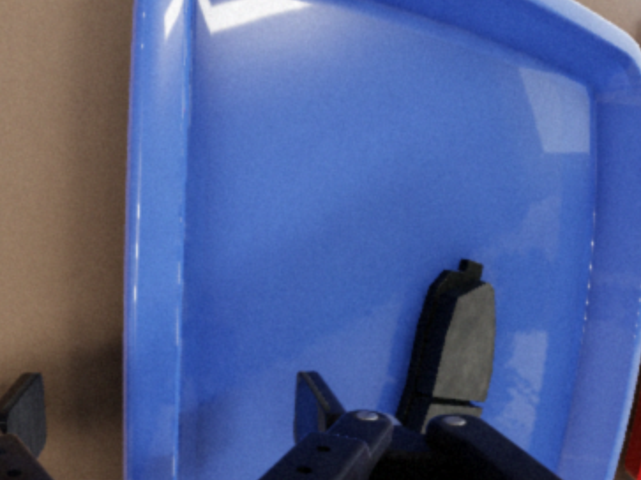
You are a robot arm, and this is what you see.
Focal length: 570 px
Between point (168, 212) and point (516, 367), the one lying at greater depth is point (516, 367).
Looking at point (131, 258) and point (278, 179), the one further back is point (278, 179).
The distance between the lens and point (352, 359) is 0.203 m.
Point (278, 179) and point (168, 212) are 0.055 m apart.
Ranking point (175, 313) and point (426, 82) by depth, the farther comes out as point (426, 82).
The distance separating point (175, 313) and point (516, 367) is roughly 0.179 m.
